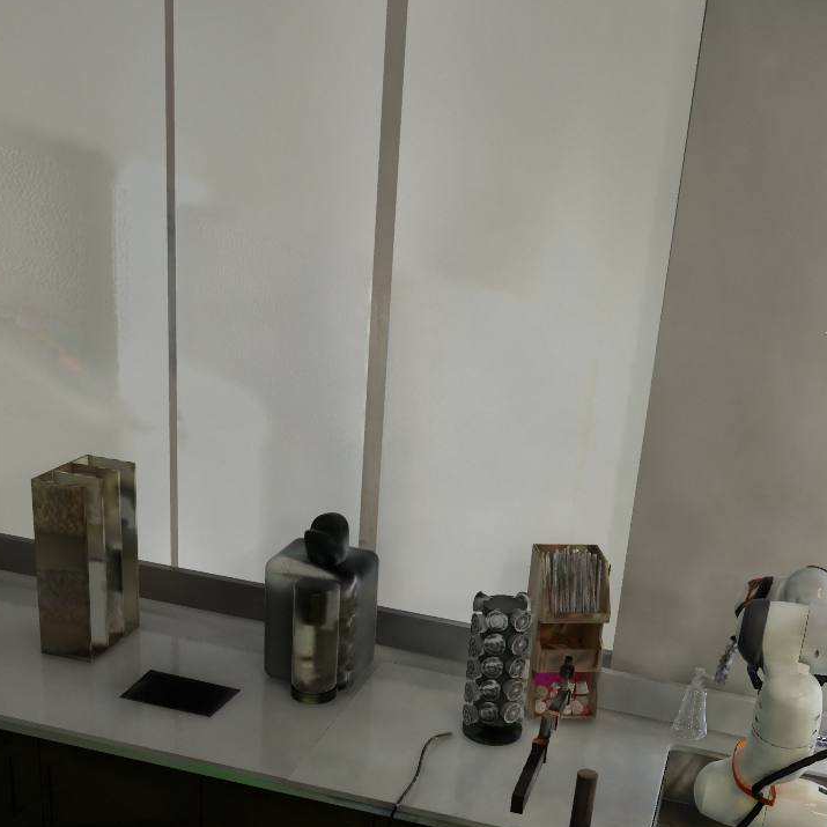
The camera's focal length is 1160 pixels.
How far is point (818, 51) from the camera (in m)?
2.378
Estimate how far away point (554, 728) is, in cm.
229.4
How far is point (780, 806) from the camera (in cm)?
198.8
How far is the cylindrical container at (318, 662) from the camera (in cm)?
290.0
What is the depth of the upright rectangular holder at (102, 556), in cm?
297.0
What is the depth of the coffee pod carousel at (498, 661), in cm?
276.3
